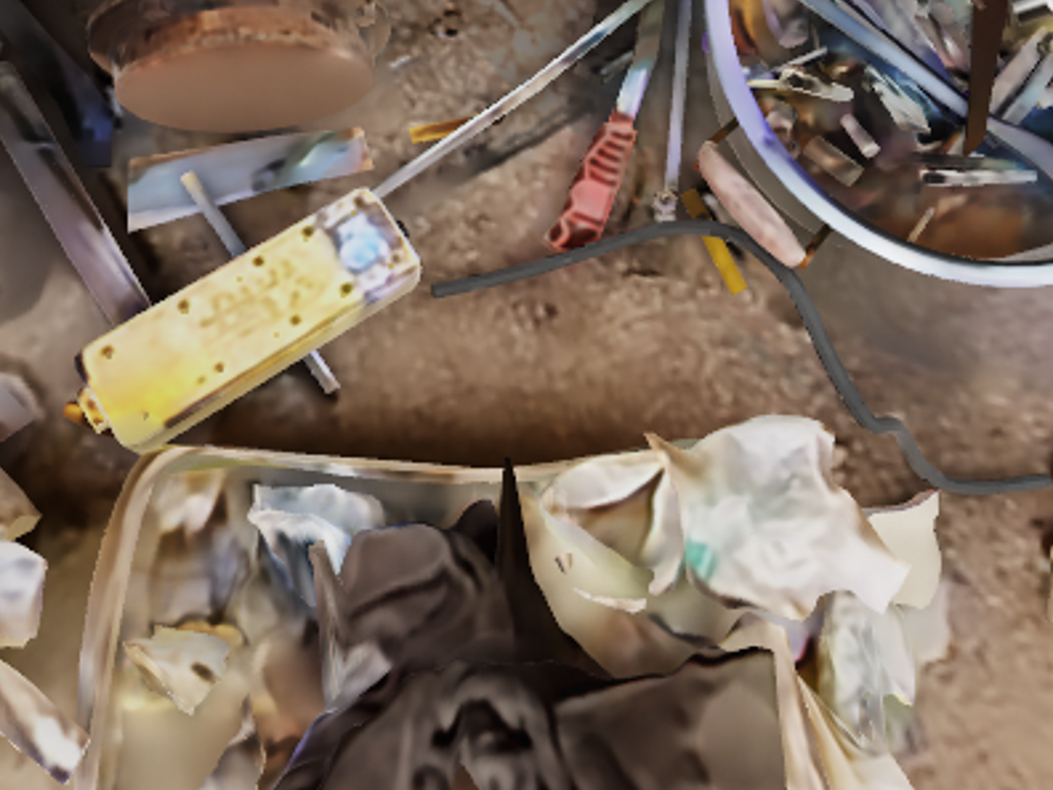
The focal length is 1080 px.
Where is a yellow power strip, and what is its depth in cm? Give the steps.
Location: (163, 381)
Edges: (86, 417), (405, 226)
Size in pixels = √((405 − 86)² + (417 − 226)²) = 372 px
True size ≈ 19.4 cm
Depth = focal length × true size / size in pixels = 1080 × 19.4 / 372 = 56.3 cm
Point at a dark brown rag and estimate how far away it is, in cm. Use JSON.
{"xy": [479, 629], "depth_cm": 51.8}
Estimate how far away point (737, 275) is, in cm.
67.0
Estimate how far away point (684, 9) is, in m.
0.704
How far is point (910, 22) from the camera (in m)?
0.632
